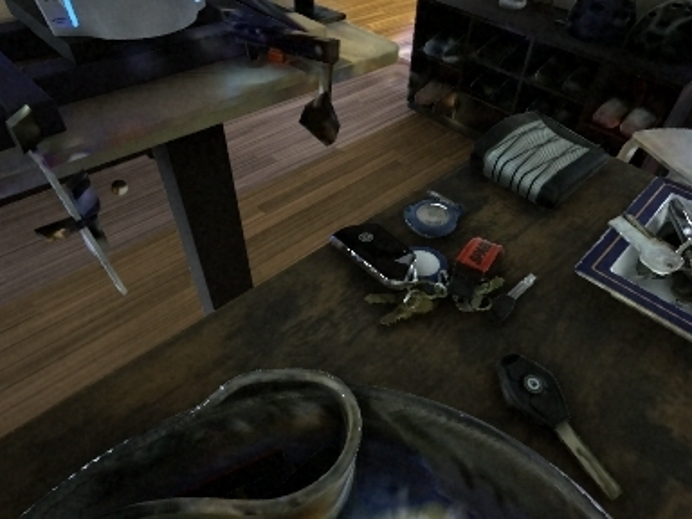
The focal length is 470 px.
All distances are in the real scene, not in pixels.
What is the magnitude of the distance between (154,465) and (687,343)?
0.320 m

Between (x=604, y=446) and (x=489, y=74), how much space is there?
1.829 meters

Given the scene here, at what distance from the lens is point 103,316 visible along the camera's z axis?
4.127 ft

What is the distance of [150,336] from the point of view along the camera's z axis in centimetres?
121.4

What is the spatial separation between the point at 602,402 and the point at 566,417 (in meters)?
0.033

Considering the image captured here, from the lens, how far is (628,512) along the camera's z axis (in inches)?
8.66

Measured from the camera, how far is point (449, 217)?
36.2cm

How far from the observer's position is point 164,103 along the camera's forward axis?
0.571m

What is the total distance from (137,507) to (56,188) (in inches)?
16.64

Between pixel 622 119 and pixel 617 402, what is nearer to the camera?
pixel 617 402

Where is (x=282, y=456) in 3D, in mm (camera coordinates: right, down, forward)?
(-29, 90, 217)

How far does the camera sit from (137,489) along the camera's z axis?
0.209 meters

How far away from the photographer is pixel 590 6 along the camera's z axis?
143.4 cm

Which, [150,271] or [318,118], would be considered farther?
[150,271]

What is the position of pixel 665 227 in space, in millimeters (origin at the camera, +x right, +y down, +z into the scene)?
(263, -26, 365)

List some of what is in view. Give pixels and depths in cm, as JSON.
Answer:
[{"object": "keychain", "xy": [440, 215], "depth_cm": 36.2}, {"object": "black car key", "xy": [537, 397], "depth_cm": 25.1}, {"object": "dark helmet", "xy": [691, 42], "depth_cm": 124.9}, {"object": "keys", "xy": [655, 249], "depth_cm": 31.4}]

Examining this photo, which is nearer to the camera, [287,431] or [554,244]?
[287,431]

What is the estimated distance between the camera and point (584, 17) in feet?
4.753
